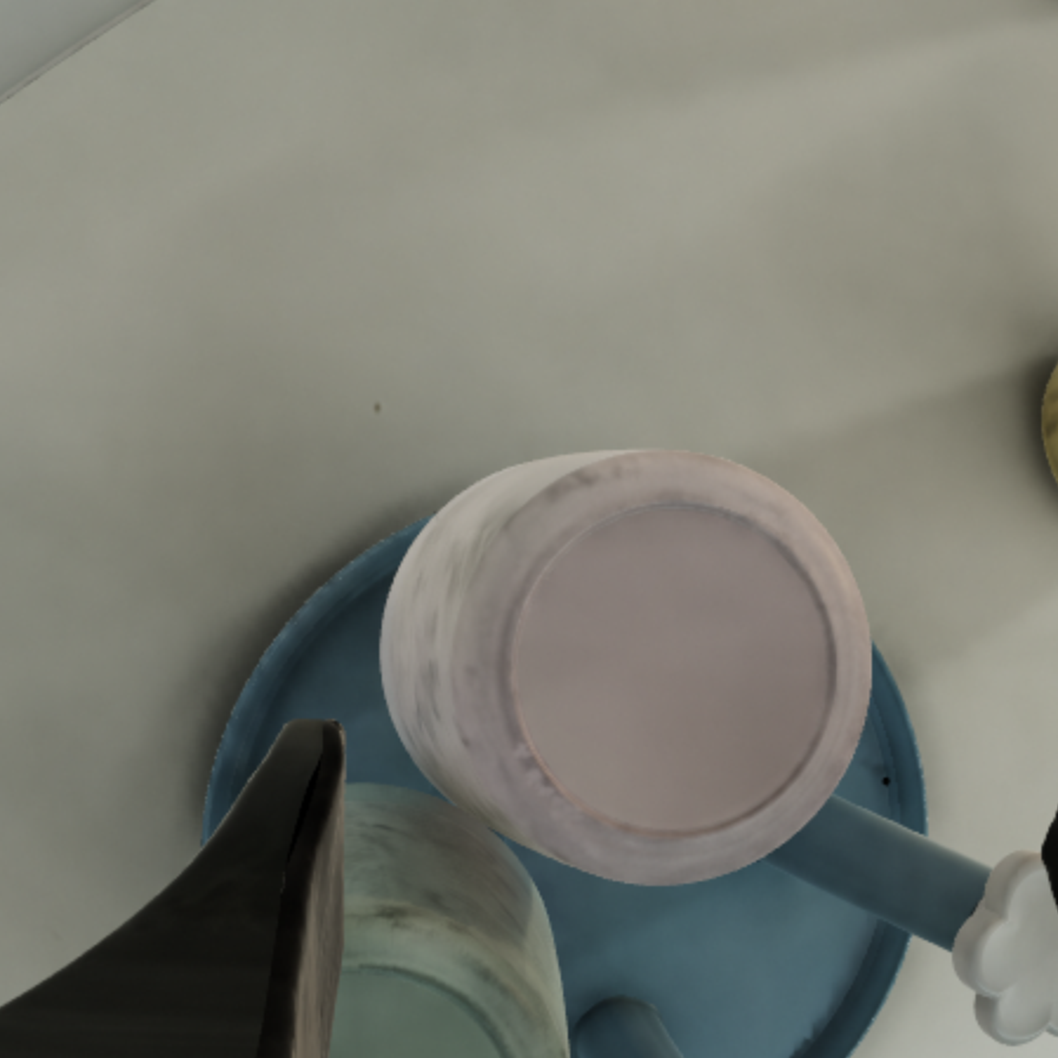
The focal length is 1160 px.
Tell me the width of the pink cup at [609, 691] in the real world. Report lengths in cm. Just the number.

6

Depth estimate for the pink cup at [609, 691], please. Report lengths in cm. Just the number.

14

